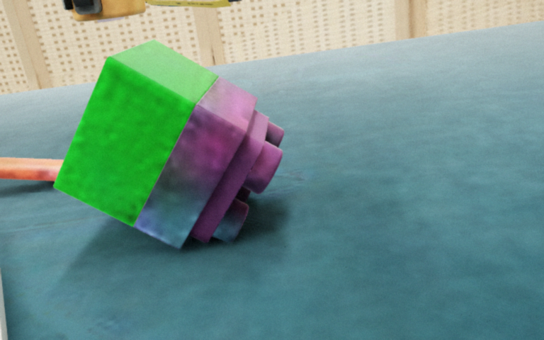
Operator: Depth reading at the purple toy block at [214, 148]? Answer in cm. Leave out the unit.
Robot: 18.2
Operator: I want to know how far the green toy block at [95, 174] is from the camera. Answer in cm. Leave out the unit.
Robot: 18.8
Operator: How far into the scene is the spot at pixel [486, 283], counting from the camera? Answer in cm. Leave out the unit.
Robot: 15.5
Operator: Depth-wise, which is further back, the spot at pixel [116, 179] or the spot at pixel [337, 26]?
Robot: spot at pixel [337, 26]
